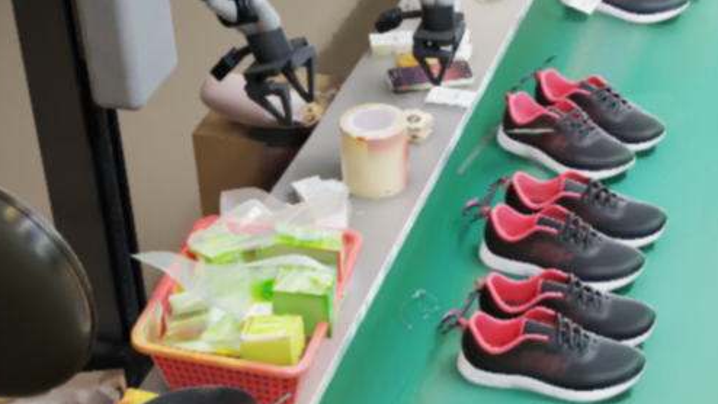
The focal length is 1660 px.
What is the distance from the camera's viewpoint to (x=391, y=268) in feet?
8.293

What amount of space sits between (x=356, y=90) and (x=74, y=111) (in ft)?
1.632

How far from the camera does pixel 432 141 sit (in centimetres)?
279.1

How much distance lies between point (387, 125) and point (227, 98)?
0.580 meters

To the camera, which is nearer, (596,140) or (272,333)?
(272,333)

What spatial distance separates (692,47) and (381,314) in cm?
96.9

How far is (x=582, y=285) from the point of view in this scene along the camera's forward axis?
91.78 inches

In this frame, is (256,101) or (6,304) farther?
(256,101)

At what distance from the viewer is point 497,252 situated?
8.177 ft

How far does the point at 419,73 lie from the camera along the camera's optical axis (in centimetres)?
296.0

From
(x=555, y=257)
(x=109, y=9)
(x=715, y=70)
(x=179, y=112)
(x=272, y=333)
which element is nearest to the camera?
(x=272, y=333)

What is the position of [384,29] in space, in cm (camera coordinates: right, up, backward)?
(4.4, 29.5, -283.7)

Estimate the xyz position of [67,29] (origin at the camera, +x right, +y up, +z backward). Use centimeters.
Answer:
(-48.0, 28.4, -273.7)

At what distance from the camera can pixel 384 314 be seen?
2431 mm

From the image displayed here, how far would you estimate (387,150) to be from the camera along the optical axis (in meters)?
2.609

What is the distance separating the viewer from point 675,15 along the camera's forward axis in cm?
312.0

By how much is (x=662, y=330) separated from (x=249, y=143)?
1109 mm
